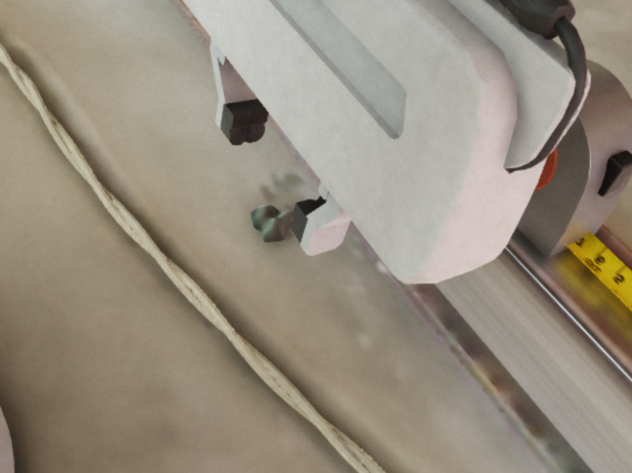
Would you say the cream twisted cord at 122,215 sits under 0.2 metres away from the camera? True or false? false
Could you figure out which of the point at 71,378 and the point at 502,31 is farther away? point at 71,378
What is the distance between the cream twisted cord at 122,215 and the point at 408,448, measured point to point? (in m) 0.161
